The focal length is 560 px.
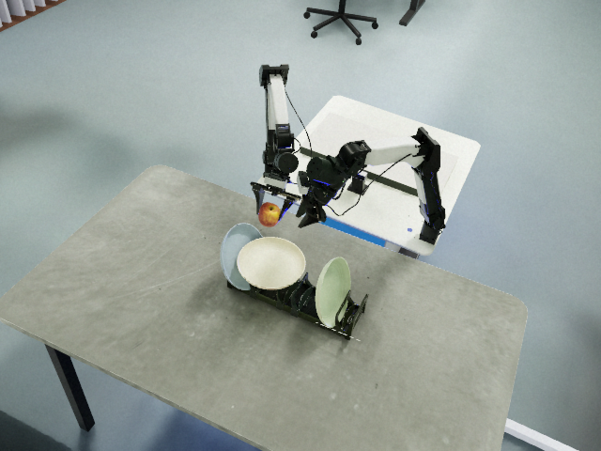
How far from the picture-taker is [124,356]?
1.464m

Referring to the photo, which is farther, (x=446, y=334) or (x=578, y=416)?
(x=578, y=416)

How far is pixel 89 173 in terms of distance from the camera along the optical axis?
3.112 meters

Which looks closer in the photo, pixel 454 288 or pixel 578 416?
pixel 454 288

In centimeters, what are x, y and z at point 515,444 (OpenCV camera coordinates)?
(84.1, 85.9, 216.0)

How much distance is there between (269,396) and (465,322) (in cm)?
62.3

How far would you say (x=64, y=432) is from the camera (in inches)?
81.31

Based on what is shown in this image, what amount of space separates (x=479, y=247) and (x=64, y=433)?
2.120 meters

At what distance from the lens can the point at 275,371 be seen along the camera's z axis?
1.466m

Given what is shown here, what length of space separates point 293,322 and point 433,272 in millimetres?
497

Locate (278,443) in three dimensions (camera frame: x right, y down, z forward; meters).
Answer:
(-0.053, 0.521, 1.328)

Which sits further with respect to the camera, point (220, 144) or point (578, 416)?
point (220, 144)

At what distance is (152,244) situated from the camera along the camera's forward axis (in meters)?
1.754

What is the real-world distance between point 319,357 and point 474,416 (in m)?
0.426

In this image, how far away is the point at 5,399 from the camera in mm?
2139

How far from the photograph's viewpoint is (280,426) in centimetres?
136.0

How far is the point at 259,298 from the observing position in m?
1.622

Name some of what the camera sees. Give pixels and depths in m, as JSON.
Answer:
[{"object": "cream plate", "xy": [282, 262], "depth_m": 1.631}]
